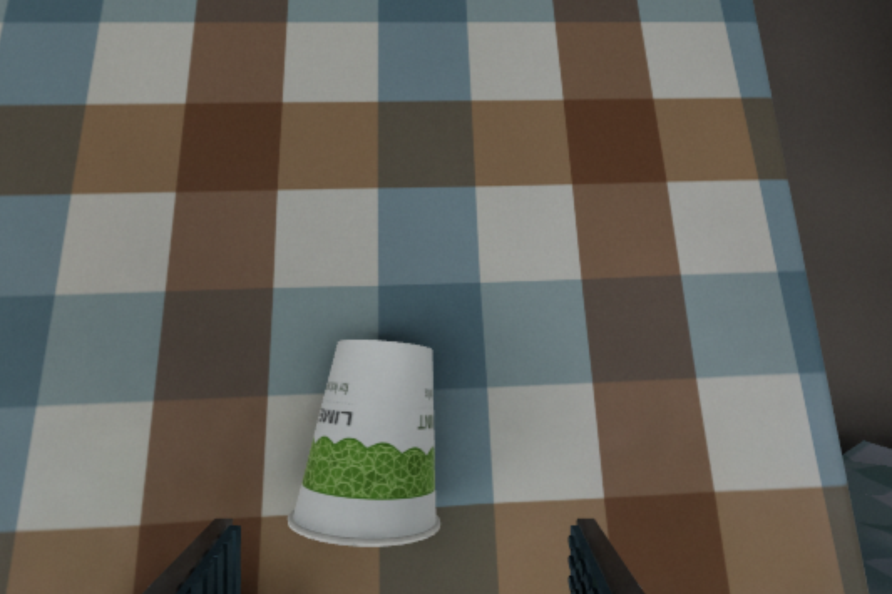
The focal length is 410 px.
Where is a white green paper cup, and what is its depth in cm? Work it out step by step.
Location: (389, 489)
Endpoints: (311, 443), (434, 443)
Span in the image = 434 - 311 = 123 px
Physical span ≈ 5.8 cm
Distance from the camera = focal length * physical span / span in the image = 410 * 5.8 / 123 = 19.3 cm
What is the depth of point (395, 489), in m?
0.178
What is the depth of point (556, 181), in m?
0.279
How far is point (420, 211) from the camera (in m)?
0.270
